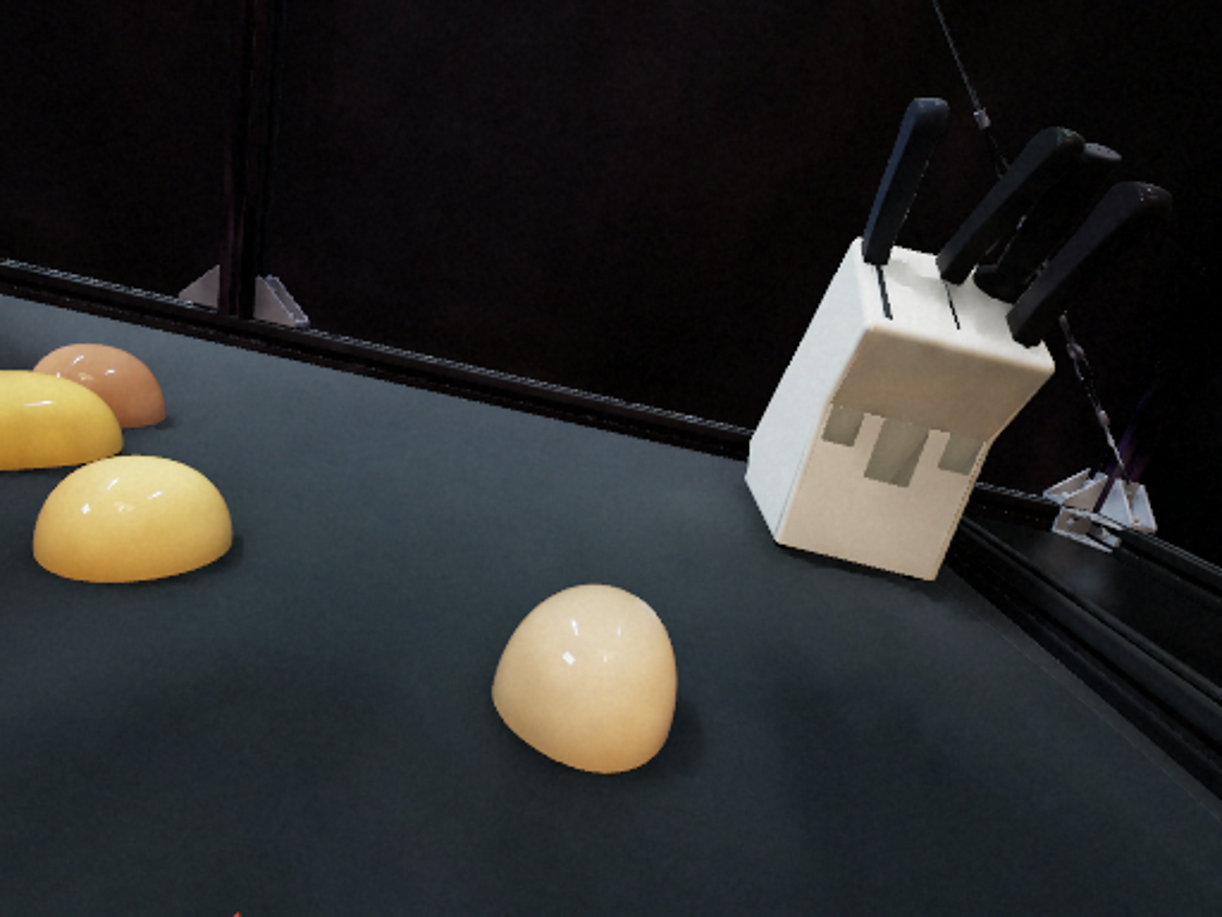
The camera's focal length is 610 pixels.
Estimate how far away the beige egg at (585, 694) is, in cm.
12.4
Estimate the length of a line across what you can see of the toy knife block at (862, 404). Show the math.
Real size ≈ 9.6 cm
Opposite edges: (788, 366), (980, 465)
Apparent size = √((980 - 788)² + (465 - 366)²) = 216 px
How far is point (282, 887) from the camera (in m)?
0.090
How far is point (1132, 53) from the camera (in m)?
0.364
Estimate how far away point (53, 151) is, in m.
0.378
